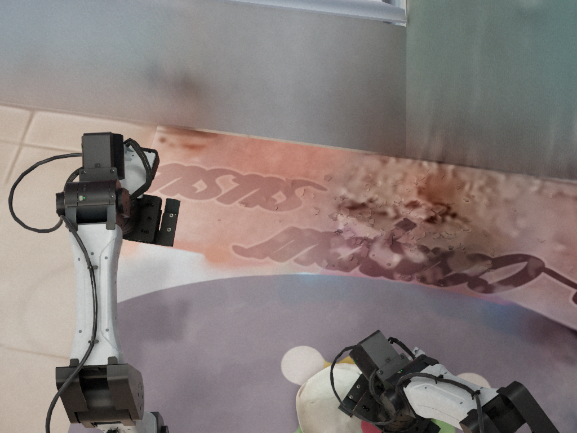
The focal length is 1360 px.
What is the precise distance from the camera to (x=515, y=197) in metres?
2.34

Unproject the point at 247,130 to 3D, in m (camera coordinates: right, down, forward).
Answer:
(-0.073, -0.155, 2.447)

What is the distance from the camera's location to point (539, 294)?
2.24 meters

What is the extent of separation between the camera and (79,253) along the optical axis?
5.624ft

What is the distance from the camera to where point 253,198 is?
2.38 m

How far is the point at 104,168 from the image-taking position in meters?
1.79

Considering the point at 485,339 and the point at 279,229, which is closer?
the point at 485,339

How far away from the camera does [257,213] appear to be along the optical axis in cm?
236.2

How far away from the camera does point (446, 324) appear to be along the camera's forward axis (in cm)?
221.7

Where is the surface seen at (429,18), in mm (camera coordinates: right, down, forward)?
(216, -305, 2093)

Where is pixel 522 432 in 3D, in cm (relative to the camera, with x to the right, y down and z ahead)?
(36.1, 33.3, 210.5)

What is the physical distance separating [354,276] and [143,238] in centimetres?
49.6

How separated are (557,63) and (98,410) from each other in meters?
0.91

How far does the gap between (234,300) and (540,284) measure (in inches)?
19.97

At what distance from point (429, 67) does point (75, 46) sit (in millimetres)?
618

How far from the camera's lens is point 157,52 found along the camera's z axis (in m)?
2.31

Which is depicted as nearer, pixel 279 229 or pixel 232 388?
pixel 232 388

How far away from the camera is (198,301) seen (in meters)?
2.27

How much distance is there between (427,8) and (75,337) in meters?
0.77

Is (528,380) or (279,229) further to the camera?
(279,229)

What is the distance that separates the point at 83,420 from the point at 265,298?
585 millimetres
